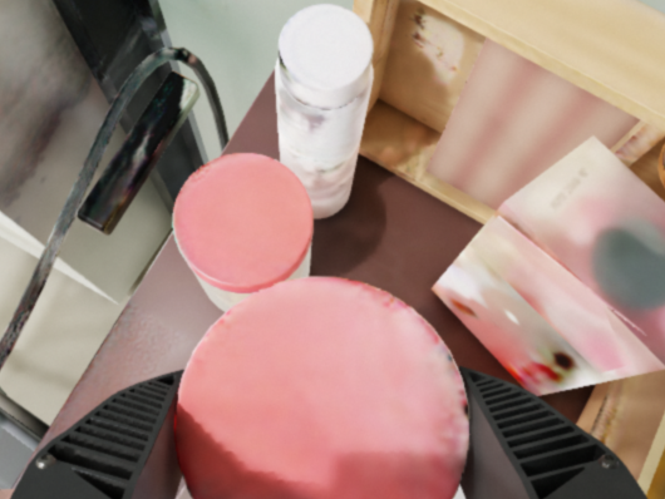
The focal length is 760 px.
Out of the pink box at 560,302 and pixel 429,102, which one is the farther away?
pixel 429,102

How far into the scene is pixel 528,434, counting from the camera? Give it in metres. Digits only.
0.164

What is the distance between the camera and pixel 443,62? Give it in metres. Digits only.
0.432

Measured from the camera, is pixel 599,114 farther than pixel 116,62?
no

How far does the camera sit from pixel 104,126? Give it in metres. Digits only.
0.617

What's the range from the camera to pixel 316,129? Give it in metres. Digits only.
0.360

